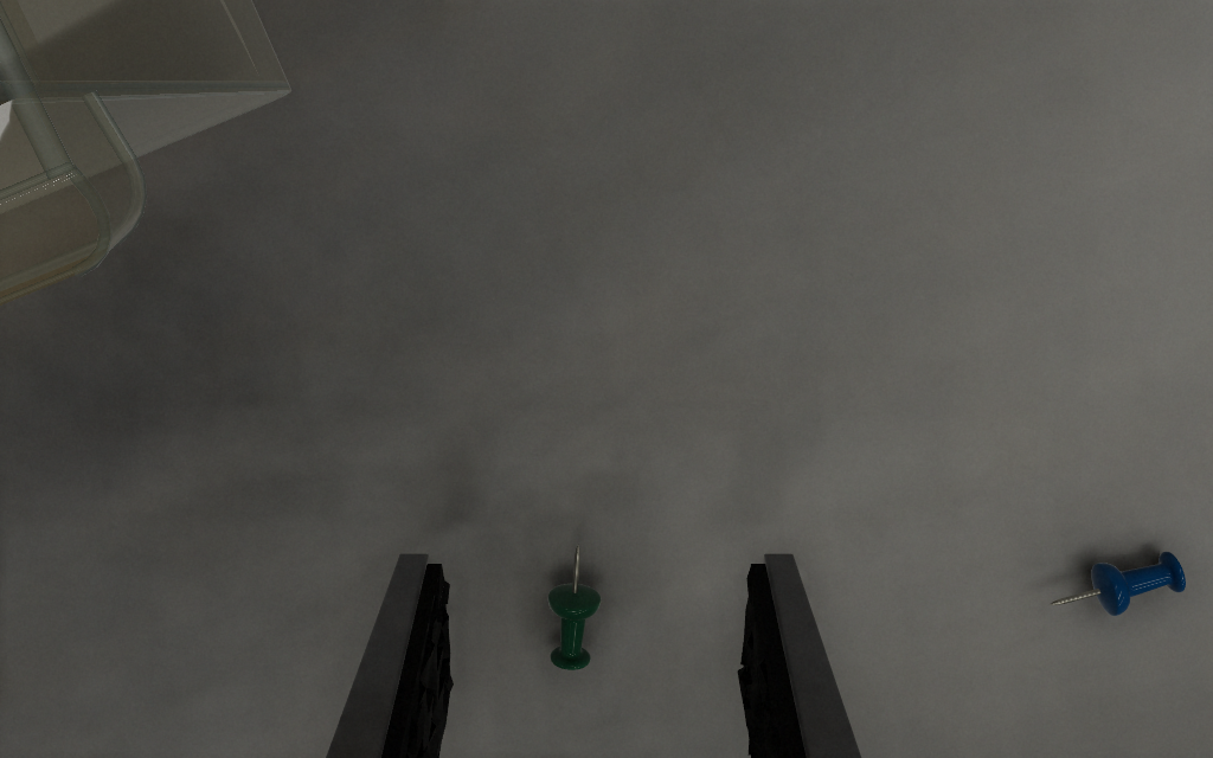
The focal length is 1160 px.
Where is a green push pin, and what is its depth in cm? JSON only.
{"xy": [582, 608], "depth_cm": 19.2}
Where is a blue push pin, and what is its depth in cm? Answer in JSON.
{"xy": [1120, 591], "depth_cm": 19.0}
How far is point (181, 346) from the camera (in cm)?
19.1
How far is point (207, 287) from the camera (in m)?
0.189
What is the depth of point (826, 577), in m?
0.200
